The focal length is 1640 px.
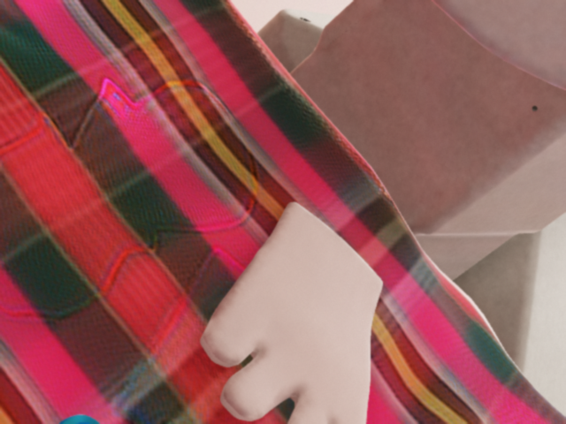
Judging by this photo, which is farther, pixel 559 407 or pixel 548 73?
pixel 559 407

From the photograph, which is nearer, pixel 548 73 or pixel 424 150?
pixel 548 73

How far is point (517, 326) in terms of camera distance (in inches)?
52.68

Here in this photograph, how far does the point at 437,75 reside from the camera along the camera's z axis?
3.796ft

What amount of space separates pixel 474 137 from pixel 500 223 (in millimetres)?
101

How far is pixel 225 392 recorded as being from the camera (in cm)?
84.4

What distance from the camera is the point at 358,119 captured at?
1203 millimetres

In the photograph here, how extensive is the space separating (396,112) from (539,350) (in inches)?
11.16

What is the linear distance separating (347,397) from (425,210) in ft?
0.939

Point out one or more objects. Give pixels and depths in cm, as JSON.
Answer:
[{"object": "white glove", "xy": [282, 303], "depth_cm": 90.6}]

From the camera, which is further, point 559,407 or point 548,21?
point 559,407

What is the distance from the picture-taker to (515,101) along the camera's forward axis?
1.115 metres

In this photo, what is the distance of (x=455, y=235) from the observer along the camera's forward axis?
1222 millimetres

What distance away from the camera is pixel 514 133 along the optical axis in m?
1.115

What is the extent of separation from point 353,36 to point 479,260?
0.734 ft

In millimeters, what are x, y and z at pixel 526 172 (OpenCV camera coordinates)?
(169, -27, 1136)

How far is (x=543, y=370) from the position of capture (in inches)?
53.40

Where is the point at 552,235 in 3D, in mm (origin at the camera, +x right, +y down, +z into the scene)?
(224, 20, 1364)
